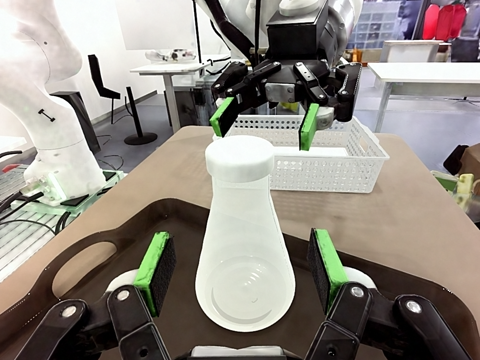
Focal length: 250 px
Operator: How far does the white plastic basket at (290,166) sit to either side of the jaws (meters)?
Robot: Right: 0.080 meters.
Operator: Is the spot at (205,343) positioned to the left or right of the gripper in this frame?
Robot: Left.
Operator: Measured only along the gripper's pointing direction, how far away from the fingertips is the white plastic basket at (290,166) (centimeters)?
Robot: 26.2 centimeters.
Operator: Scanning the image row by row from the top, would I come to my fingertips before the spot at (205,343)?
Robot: Yes.
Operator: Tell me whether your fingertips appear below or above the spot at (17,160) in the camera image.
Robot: Below.
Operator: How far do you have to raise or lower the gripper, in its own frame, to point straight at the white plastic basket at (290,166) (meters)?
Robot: Down: 0.072 meters.
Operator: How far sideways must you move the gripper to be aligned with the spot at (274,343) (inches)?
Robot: Right: 1.2 inches.
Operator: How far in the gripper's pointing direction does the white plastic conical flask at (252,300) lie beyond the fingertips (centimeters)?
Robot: 2.4 centimeters.
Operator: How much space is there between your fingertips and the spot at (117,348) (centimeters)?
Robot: 18.5 centimeters.
